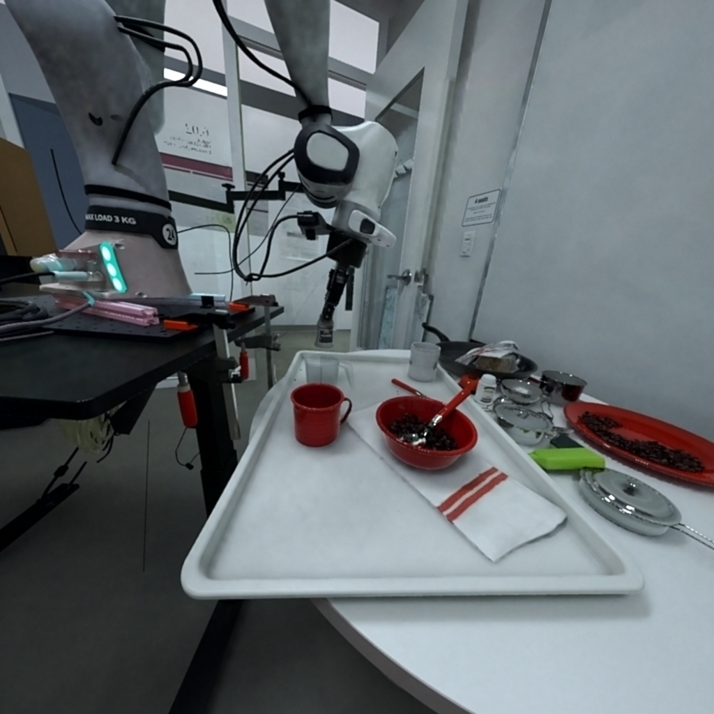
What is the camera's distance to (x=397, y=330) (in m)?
1.632

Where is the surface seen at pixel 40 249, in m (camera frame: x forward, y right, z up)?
(1.342, -1.697, 0.574)

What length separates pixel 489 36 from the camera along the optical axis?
1.088 m

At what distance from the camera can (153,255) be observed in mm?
437

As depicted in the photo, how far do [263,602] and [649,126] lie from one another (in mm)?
1774

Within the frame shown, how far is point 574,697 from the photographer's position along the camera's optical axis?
19.2cm

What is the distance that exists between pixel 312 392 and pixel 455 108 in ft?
5.485

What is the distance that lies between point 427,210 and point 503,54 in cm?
60.5

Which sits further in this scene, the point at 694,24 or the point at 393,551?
the point at 694,24

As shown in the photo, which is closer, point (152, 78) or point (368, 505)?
point (368, 505)

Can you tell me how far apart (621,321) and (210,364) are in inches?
42.74

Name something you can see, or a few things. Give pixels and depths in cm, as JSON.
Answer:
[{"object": "red mug", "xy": [318, 397], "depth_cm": 47.6}, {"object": "red plate", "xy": [689, 444], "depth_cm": 50.7}]

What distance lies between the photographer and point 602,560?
0.279 meters

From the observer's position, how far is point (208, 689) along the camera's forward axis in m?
0.586

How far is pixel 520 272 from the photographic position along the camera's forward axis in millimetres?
1013

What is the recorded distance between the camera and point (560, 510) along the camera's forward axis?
1.084 feet

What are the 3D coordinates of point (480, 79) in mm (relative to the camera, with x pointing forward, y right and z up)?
(1138, 563, 1264)

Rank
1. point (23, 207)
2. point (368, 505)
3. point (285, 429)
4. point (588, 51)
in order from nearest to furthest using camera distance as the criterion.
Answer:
1. point (368, 505)
2. point (285, 429)
3. point (588, 51)
4. point (23, 207)
